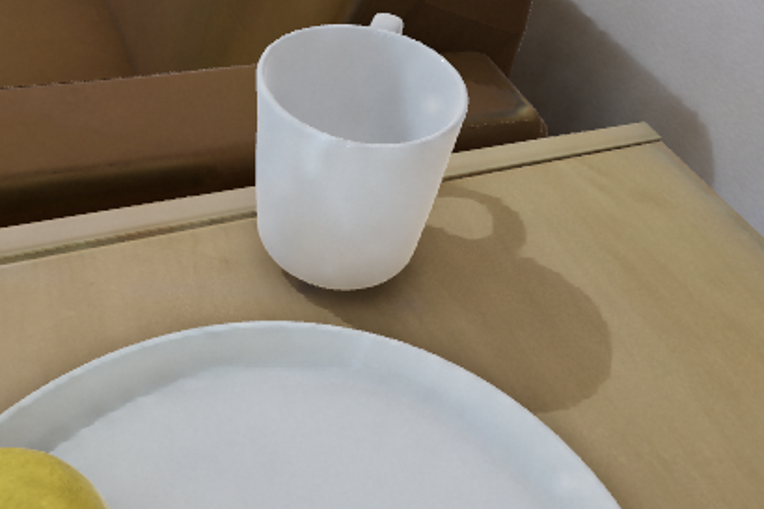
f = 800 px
I'm curious how wide the white mug @ column 332, row 166 is. In inches, please. No need to be exact. -> 3 inches.
How long is the white mug @ column 332, row 166 physically? In inches, please. No need to be exact. -> 5 inches.
Range to the white mug @ column 332, row 166? In inches, please. No need to be exact. -> 12 inches.
